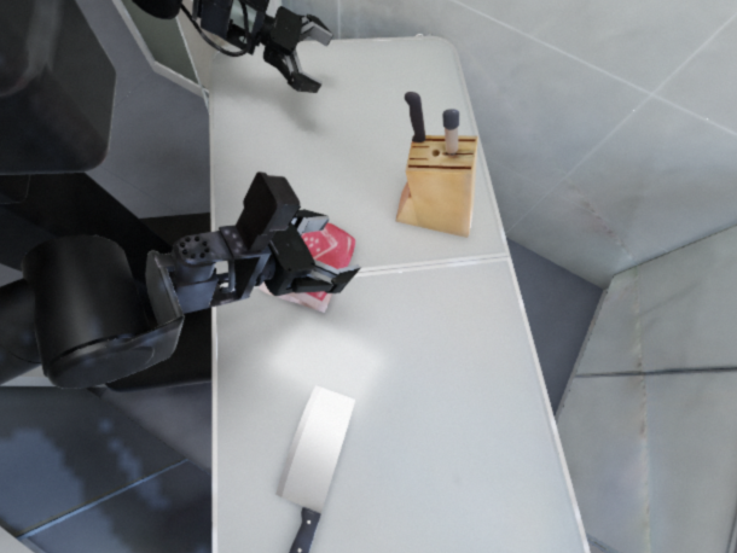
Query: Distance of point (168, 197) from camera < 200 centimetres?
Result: Yes.
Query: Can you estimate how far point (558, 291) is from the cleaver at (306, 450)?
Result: 128 centimetres.
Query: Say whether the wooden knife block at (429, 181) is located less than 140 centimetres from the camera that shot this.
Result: Yes.
